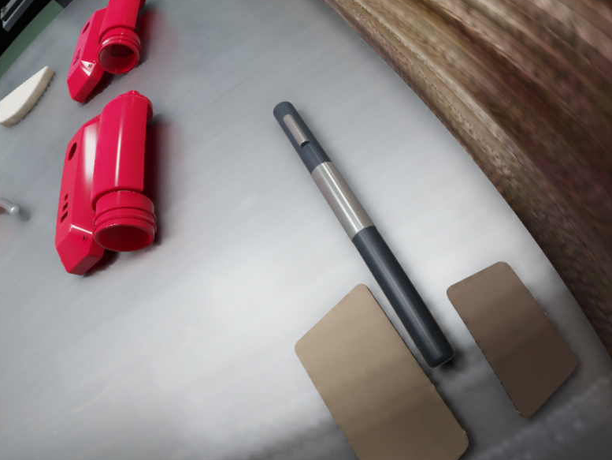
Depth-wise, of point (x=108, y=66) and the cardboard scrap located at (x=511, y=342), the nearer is the cardboard scrap located at (x=511, y=342).
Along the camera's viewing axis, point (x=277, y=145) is 18 cm out.
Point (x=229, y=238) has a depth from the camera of 17 cm.
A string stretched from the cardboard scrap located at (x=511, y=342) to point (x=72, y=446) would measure 21 cm.
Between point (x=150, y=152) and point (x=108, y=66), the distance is 10 cm.
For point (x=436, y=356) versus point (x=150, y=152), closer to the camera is point (x=436, y=356).
